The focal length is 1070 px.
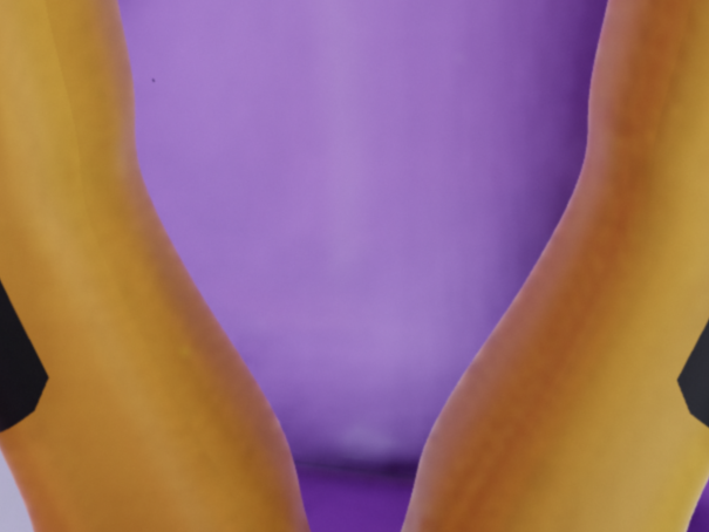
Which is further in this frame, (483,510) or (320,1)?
(320,1)

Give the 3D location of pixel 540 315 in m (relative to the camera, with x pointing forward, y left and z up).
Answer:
(0.067, -0.012, -0.003)

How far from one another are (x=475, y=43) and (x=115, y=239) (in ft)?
0.497

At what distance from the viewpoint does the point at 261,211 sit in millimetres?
224

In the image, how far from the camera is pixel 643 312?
61 millimetres

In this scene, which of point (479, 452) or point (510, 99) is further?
point (510, 99)

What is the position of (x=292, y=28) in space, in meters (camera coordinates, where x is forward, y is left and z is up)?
(0.208, 0.012, 0.046)

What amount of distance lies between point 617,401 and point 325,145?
0.159m

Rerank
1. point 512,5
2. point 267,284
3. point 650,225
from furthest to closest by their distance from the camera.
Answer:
point 267,284, point 512,5, point 650,225

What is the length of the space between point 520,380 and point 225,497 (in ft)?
0.063

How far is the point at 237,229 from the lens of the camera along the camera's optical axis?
22.7cm

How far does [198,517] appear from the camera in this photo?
0.064 meters

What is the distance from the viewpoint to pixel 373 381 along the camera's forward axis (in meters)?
0.236

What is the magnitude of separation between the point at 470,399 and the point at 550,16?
0.462ft

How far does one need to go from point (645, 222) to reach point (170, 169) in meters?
0.173

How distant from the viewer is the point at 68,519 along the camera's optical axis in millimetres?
64

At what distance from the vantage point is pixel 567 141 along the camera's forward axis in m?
0.207

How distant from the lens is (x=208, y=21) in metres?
0.209

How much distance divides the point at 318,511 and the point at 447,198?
0.075 metres

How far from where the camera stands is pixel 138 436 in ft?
0.205

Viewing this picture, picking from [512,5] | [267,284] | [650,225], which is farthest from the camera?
[267,284]

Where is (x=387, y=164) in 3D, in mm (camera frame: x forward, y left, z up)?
(215, -7, 20)

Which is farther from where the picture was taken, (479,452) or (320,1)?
(320,1)
